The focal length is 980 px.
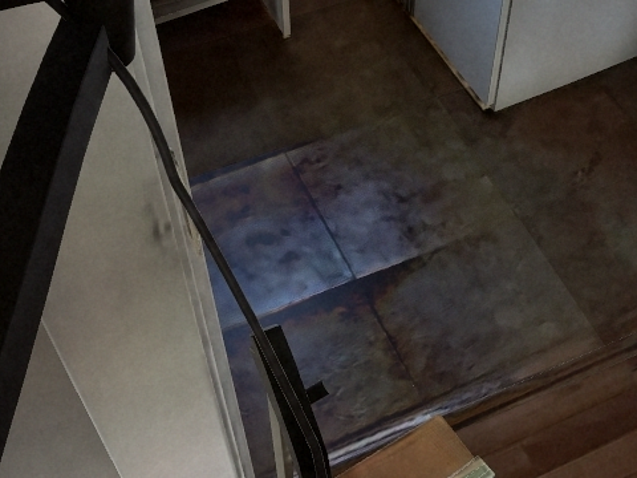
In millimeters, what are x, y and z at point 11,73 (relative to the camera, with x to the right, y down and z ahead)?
(-175, -94, 570)

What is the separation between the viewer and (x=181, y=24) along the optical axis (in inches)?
76.34

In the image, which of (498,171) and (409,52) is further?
(409,52)

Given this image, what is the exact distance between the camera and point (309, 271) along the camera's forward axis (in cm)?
160.7

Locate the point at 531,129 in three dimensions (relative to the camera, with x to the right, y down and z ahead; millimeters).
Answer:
(388, -200, 1779)

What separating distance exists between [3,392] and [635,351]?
1366 mm

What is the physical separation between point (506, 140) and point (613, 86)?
0.255 meters

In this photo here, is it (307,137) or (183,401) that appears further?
(307,137)

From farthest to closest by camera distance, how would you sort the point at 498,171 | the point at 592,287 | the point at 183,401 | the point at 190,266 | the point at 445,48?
the point at 445,48
the point at 498,171
the point at 592,287
the point at 183,401
the point at 190,266

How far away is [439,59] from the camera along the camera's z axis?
1.882 metres

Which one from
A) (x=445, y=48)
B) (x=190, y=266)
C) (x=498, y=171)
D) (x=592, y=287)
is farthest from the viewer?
(x=445, y=48)

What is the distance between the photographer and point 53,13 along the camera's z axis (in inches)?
21.68

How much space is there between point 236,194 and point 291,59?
0.337 metres

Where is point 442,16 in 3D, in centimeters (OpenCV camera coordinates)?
(22.9, -41.0, 180.8)

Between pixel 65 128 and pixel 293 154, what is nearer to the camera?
pixel 65 128

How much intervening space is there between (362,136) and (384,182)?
4.40 inches

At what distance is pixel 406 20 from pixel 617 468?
969mm

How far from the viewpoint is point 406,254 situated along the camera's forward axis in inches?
63.95

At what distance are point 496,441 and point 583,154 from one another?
1.921 ft

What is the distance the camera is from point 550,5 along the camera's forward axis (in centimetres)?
164.6

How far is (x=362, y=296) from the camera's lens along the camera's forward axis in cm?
157.8

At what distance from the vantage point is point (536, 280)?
1592 mm

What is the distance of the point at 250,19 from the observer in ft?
6.388
